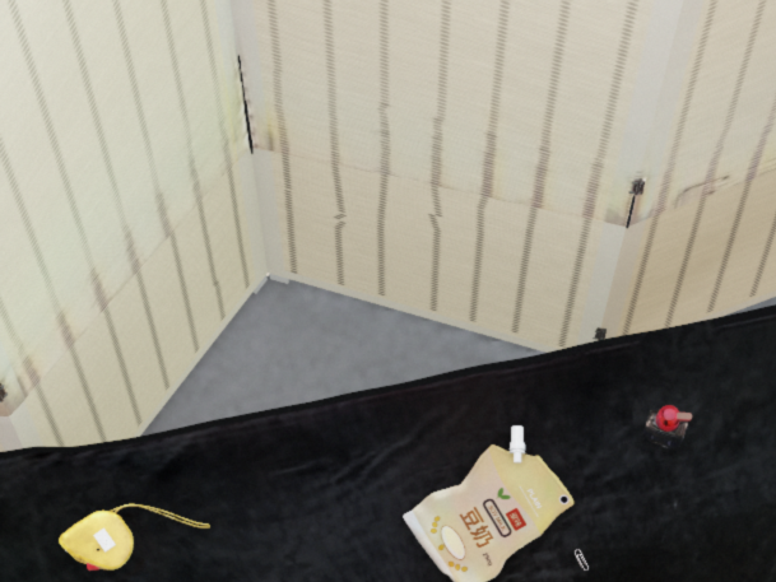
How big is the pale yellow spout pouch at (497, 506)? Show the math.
True size ≈ 18.7 cm
Edge pixels: (432, 559), (548, 467)
Size in pixels = √((548 - 432)² + (559 - 467)²) = 148 px
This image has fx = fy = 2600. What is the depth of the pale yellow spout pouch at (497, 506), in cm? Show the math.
Distance = focal length · true size / size in pixels = 2600 · 18.7 / 148 = 328.5 cm
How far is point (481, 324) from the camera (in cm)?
394.8
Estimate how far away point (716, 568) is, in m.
3.21
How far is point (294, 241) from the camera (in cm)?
382.7
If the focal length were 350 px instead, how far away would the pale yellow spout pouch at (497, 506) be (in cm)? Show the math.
Distance = focal length · true size / size in pixels = 350 · 18.7 / 148 = 44.2 cm
